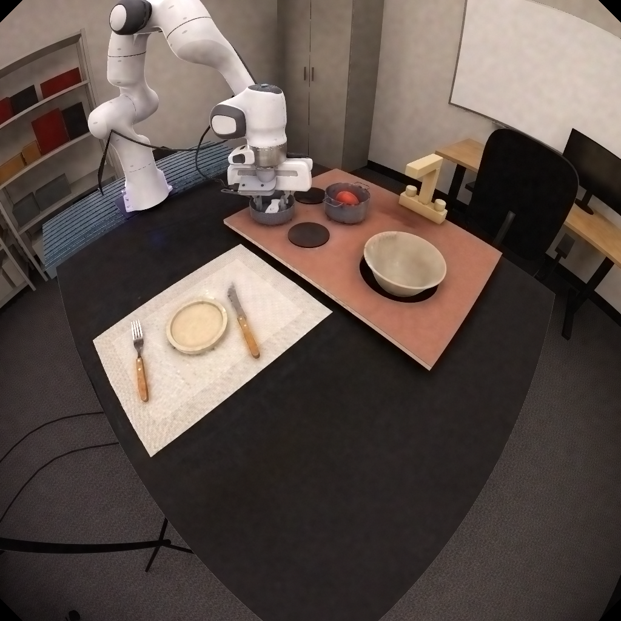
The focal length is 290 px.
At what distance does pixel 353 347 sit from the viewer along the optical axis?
53.6 cm

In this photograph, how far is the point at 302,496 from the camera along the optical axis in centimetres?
36.9

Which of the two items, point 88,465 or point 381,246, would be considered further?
point 88,465

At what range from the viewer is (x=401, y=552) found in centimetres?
30.9

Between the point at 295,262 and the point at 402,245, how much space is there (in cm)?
24.9

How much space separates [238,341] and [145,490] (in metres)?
1.05

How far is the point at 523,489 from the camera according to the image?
965 millimetres

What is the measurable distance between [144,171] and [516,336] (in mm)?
1131

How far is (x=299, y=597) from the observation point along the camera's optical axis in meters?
0.27

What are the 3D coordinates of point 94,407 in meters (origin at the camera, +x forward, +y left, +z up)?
(1.200, 1.150, -0.519)

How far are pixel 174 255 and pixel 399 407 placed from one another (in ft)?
2.10

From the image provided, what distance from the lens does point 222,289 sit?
61.9 cm

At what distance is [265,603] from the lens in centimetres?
25.9

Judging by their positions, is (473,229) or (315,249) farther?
(473,229)

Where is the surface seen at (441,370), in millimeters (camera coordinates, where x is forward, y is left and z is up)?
(503, -246, -113)

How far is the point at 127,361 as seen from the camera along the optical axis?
49.7 cm

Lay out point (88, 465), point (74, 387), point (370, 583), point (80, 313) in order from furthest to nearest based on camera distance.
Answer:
point (74, 387) > point (88, 465) > point (80, 313) > point (370, 583)

